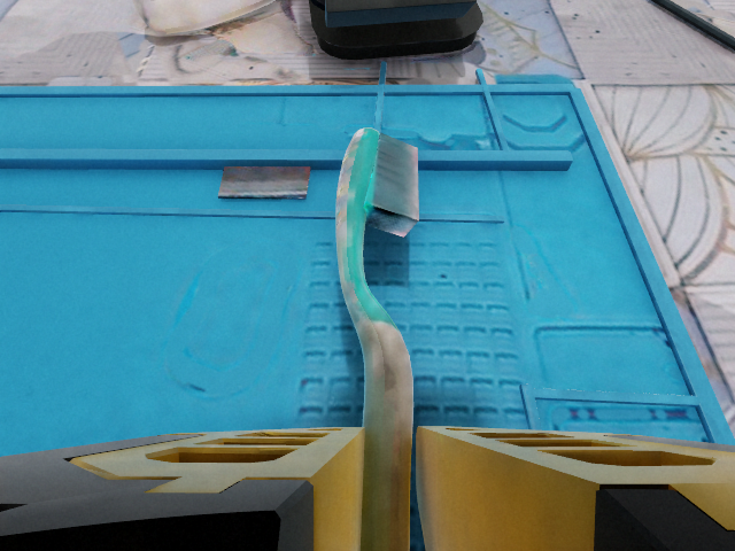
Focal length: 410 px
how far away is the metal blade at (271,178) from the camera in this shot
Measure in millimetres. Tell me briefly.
From where the picture was taken, the metal blade at (271,178) is about 155 mm away.
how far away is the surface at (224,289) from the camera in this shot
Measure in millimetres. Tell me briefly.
From where the picture was taken, the surface at (224,289) is about 132 mm away.
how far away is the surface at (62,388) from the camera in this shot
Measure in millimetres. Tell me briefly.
From where the picture was taken, the surface at (62,388) is about 115 mm away.
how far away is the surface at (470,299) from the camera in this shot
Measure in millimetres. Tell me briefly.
From where the picture was taken, the surface at (470,299) is about 130 mm away.
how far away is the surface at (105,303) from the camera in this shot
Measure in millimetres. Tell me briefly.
From where the picture was taken, the surface at (105,303) is about 129 mm away.
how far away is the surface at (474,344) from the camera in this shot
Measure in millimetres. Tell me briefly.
From where the picture was taken, the surface at (474,344) is about 122 mm away.
